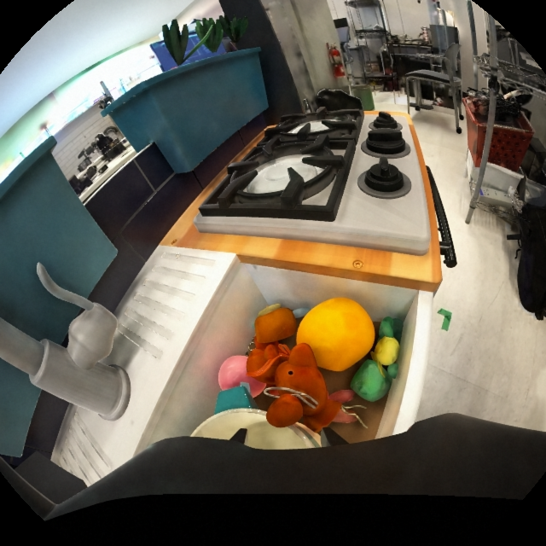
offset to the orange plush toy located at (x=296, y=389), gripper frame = Right: 0.9 cm, up: 1.1 cm, forward: 3.5 cm.
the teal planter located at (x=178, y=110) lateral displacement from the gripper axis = Left: 10.5 cm.
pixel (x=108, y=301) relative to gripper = Left: 17.7 cm, up: 5.6 cm, forward: 9.5 cm.
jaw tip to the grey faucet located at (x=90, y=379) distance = 13.5 cm.
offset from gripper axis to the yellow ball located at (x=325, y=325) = Right: 3.1 cm, up: 4.9 cm.
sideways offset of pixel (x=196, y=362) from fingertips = Left: 6.8 cm.
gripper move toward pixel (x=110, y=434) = Left: 13.8 cm, down: 4.2 cm, forward: 1.4 cm.
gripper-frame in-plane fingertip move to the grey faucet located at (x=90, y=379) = Left: 13.4 cm, up: 1.5 cm.
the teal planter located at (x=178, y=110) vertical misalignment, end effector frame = Up: 25.5 cm.
